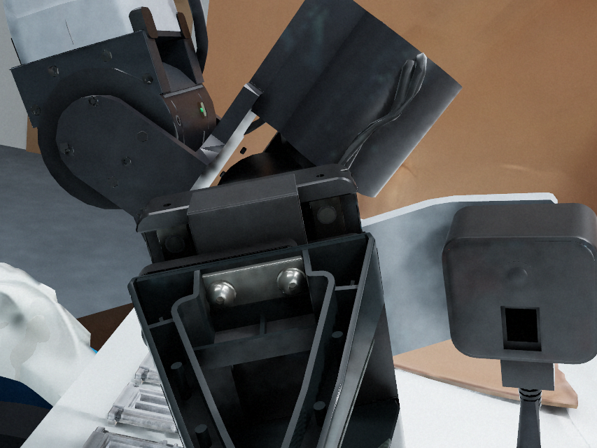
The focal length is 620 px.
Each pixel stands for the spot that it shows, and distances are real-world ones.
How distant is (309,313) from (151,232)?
55 mm

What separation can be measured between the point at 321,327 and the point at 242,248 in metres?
0.038

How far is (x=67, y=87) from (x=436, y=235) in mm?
150

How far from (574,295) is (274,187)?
0.288ft

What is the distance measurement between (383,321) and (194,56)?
0.561 feet

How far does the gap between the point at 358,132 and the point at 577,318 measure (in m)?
0.107

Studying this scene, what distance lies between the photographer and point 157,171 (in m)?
0.239

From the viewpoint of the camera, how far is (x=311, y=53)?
0.242 m

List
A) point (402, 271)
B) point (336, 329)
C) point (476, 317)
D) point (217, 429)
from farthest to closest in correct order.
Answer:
point (402, 271) > point (476, 317) > point (336, 329) > point (217, 429)

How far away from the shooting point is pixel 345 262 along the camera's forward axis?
167mm

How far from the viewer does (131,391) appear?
0.390 metres

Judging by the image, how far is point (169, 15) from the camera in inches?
10.48

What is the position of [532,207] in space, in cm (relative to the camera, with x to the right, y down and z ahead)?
(6.9, -0.5, 18.0)

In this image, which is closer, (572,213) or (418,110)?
(572,213)

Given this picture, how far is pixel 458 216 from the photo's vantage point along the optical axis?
186mm

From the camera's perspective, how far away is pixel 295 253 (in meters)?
0.165

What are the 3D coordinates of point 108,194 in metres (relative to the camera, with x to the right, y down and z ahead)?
(-0.074, -0.012, 0.244)

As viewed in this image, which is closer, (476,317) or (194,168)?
(476,317)

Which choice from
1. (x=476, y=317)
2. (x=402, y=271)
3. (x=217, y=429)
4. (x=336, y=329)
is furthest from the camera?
(x=402, y=271)

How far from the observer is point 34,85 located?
24.2 centimetres

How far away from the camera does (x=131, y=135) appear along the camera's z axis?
0.236m

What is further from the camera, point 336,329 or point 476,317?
point 476,317

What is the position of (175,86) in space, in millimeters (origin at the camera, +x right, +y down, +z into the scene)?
(-51, -57, 259)
